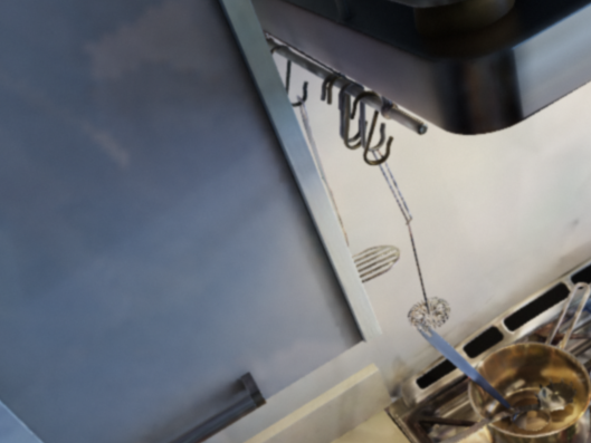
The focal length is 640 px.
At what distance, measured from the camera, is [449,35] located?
39.7 centimetres

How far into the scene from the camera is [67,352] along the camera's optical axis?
51.6cm

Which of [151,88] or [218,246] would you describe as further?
[218,246]

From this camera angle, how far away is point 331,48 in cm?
52.1

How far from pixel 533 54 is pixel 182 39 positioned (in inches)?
8.99

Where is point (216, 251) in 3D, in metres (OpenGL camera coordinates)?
(-0.066, -0.025, -0.532)

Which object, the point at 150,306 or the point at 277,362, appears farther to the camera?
the point at 277,362

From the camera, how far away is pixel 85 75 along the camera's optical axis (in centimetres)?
43.3

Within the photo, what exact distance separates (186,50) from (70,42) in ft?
0.251

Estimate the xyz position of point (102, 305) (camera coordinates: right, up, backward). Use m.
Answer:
(-0.156, -0.068, -0.510)

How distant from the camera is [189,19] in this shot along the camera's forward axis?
1.460 feet

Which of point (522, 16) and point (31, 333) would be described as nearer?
point (522, 16)

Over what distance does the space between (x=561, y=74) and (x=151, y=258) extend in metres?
0.320

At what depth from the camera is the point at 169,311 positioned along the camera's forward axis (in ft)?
1.766

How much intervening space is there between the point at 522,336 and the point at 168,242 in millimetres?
829

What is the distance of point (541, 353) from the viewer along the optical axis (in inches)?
39.44

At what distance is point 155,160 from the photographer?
1.566 ft

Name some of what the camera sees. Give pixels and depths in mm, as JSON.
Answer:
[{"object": "slotted spatula", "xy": [396, 254], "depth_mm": 881}]
